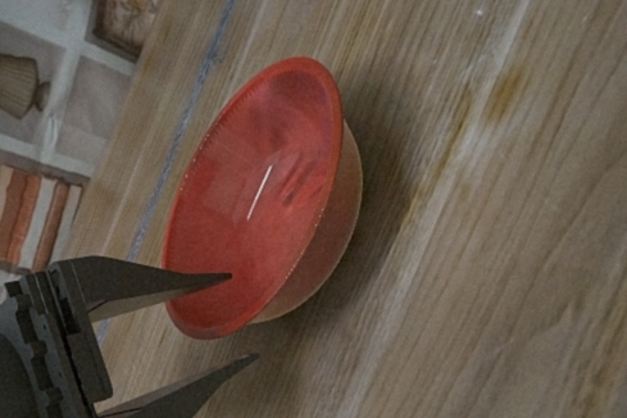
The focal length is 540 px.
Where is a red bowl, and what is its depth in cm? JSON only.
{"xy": [257, 190], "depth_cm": 37.0}
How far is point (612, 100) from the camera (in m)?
0.20
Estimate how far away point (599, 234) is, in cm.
19.4
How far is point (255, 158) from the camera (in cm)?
36.3
